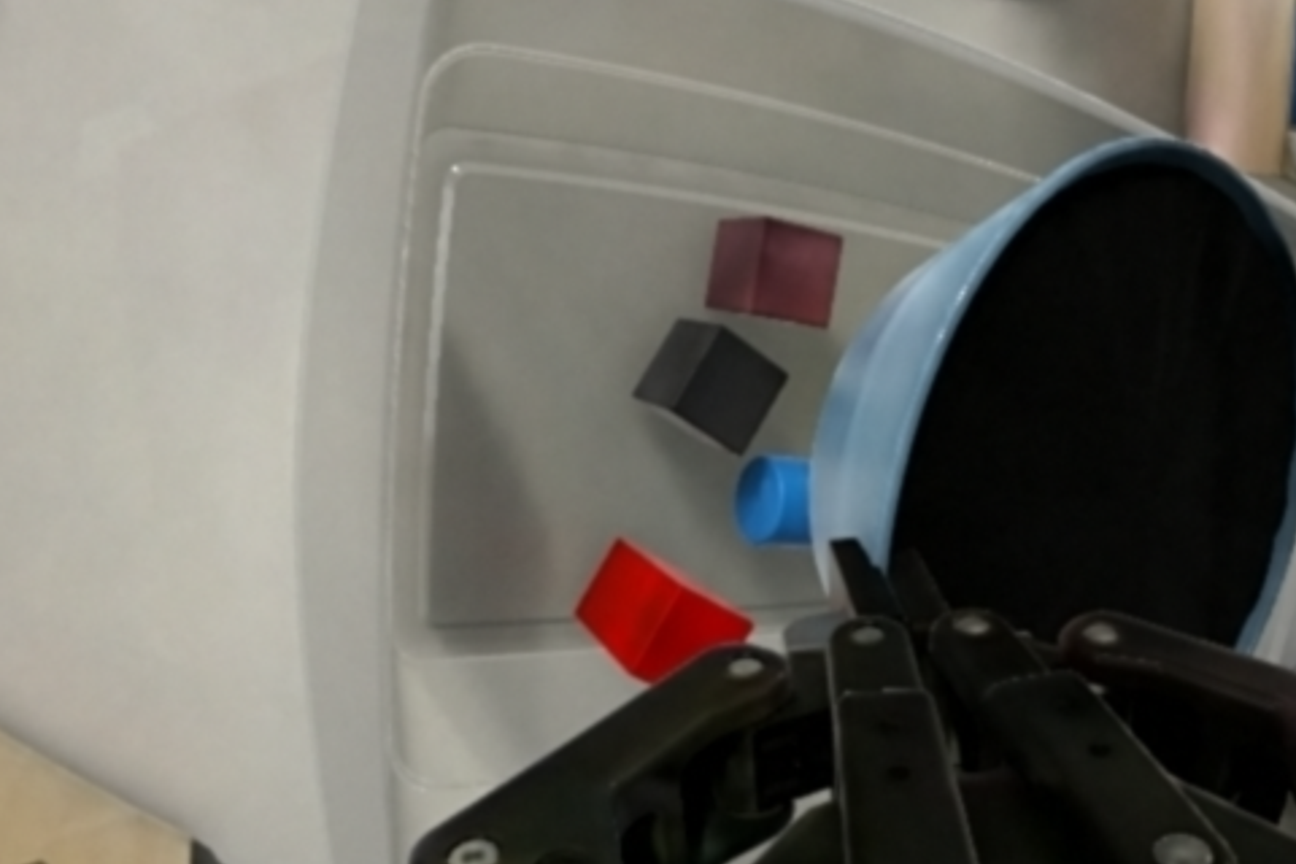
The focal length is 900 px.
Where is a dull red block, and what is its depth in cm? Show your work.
Location: (795, 257)
Opposite edges: (712, 258), (836, 279)
Size in the image = sqrt((836 - 712)^2 + (279 - 258)^2) = 126 px
Physical size ≈ 3.8 cm
Depth = focal length * physical size / size in the image = 900 * 3.8 / 126 = 27.1 cm
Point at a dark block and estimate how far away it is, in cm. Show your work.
Location: (714, 390)
Opposite edges: (659, 351), (766, 415)
Size in the image = sqrt((766 - 659)^2 + (415 - 351)^2) = 125 px
Physical size ≈ 3.8 cm
Depth = focal length * physical size / size in the image = 900 * 3.8 / 125 = 27.4 cm
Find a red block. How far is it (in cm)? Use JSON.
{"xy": [641, 587], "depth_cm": 25.5}
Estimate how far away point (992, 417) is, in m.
0.166
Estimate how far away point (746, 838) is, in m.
0.119
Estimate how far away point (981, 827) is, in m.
0.088
